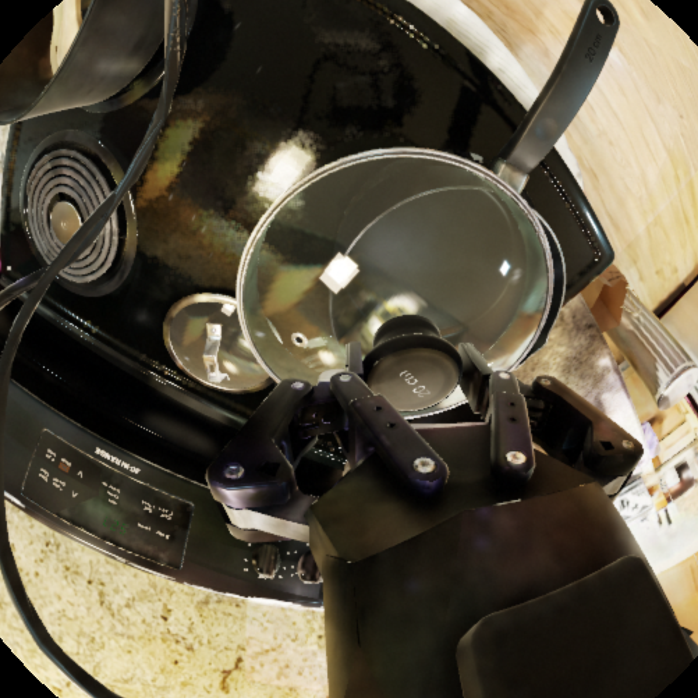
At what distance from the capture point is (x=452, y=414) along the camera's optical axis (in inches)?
19.82

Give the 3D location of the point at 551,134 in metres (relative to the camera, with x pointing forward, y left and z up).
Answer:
(0.149, -0.137, 0.147)

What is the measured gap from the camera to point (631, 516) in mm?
974

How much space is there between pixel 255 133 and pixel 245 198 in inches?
2.65

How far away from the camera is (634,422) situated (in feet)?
2.190

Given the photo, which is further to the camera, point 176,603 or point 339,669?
point 176,603

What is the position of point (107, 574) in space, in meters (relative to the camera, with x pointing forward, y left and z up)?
(0.271, 0.345, -0.317)

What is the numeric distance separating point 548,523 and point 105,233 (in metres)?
0.430

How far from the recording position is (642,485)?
1.002 meters

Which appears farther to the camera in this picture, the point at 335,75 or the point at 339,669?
the point at 335,75

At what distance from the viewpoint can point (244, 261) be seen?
0.539ft

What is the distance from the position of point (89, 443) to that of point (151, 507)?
0.376 feet

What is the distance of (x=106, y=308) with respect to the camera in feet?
1.180

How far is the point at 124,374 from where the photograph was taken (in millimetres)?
410

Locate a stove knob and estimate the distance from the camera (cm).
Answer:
(269, 556), 35.5 cm

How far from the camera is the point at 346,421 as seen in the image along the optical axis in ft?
0.405

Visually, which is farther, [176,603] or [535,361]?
[535,361]

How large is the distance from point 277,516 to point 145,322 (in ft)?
1.355
